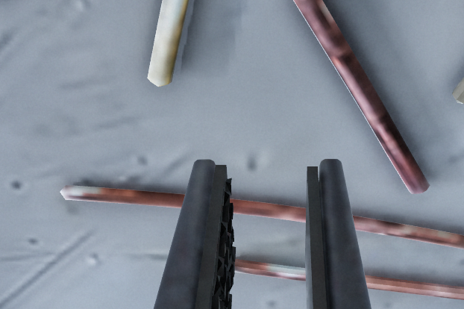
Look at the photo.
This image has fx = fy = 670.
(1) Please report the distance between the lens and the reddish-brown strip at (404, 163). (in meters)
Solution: ~0.172m
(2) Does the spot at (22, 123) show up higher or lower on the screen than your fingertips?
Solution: higher
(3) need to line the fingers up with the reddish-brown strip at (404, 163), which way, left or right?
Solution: right
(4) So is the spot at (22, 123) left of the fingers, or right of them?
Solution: left
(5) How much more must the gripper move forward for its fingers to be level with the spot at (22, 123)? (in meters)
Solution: ~0.042m
